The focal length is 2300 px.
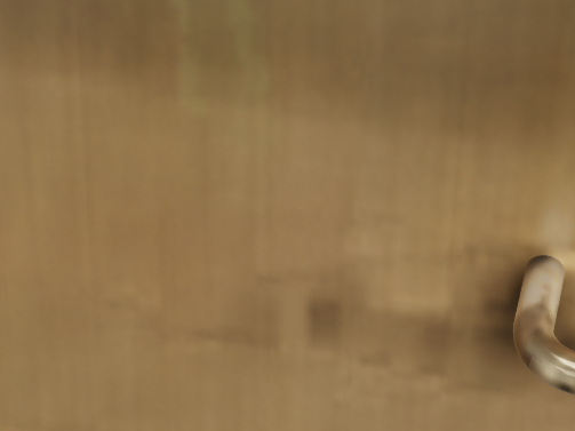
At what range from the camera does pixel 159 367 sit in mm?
508

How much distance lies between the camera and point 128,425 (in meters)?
0.521

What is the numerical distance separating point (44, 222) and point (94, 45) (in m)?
0.050

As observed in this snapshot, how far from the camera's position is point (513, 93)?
0.441 metres

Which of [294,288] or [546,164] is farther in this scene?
[294,288]

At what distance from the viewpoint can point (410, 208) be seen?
0.464 metres

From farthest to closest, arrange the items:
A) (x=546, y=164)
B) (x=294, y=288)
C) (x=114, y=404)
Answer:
1. (x=114, y=404)
2. (x=294, y=288)
3. (x=546, y=164)

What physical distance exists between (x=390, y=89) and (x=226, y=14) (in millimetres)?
35

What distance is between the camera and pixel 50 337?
20.05 inches

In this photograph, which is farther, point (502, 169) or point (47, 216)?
point (47, 216)

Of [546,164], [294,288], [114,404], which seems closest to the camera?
[546,164]

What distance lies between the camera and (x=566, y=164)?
1.471ft

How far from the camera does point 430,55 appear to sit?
44.0cm

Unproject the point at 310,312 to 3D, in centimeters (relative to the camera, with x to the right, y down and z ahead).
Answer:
(0.5, 2.1, 48.8)

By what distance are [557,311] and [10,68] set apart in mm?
120

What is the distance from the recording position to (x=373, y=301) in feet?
1.580

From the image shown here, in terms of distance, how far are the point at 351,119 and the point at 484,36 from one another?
3.5 cm

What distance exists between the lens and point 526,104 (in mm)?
442

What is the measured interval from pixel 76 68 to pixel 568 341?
11.6 cm

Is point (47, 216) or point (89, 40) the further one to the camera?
point (47, 216)

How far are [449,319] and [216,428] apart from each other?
0.066 meters

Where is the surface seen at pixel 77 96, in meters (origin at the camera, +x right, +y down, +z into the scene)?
(-0.042, -0.024, 0.465)

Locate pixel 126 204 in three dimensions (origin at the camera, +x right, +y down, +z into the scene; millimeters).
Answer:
(-34, -2, 480)
